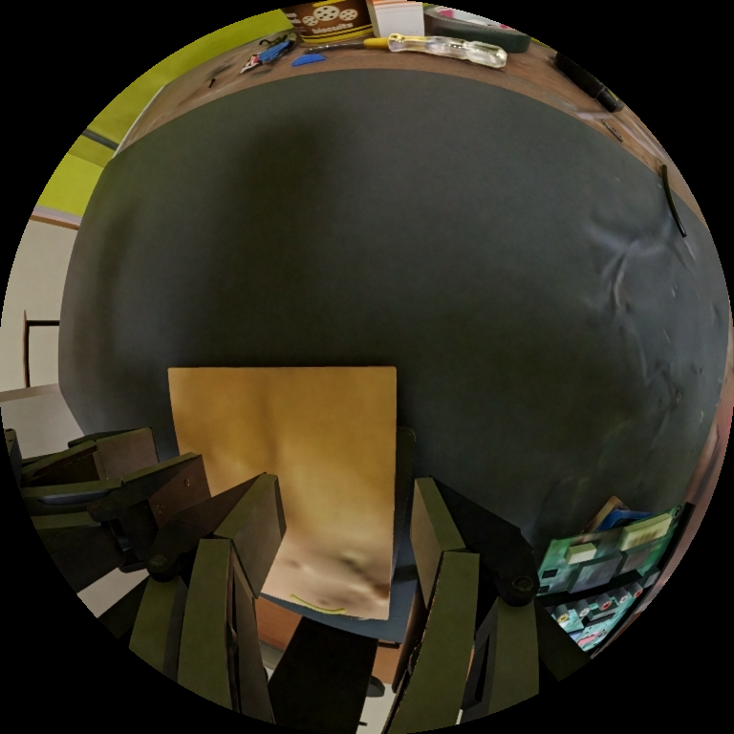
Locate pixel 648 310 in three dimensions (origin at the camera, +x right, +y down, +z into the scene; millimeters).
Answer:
(155, -31, 75)

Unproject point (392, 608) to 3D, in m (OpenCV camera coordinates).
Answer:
(0.017, 0.161, 0.115)

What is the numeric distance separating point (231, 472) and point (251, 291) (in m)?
0.09

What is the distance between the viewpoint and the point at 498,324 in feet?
0.31

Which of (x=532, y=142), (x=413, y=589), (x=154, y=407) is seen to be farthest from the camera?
(x=154, y=407)

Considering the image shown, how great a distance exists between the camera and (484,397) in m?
0.10

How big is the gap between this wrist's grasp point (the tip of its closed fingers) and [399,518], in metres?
0.03

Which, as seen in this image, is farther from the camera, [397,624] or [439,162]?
[397,624]

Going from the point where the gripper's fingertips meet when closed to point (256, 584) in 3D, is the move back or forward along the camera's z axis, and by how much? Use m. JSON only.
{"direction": "back", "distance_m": 0.035}

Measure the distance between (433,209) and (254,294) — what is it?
9.2cm

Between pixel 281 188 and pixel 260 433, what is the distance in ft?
0.41

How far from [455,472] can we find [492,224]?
0.11m

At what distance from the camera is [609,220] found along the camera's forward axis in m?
0.07

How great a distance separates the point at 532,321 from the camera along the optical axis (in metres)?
0.09

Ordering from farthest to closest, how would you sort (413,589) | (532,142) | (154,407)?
(154,407), (413,589), (532,142)

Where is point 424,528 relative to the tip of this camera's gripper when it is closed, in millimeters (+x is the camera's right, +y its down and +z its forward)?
(24, -5, -23)

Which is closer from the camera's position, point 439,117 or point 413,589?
point 439,117

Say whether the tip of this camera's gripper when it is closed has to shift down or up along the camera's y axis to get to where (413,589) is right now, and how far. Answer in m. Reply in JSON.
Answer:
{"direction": "down", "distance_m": 0.083}

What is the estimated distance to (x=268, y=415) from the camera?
4.05 inches

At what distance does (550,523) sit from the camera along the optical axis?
0.09 meters

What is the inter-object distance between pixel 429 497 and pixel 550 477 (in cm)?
7.6

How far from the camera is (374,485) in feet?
0.32

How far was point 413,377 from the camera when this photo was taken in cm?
10.2

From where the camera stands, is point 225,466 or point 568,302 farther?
point 225,466

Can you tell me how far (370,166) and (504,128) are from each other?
0.274 ft

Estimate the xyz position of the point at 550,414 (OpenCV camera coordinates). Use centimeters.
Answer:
(8.2, 2.1, 9.2)

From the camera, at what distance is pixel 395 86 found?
0.289 ft
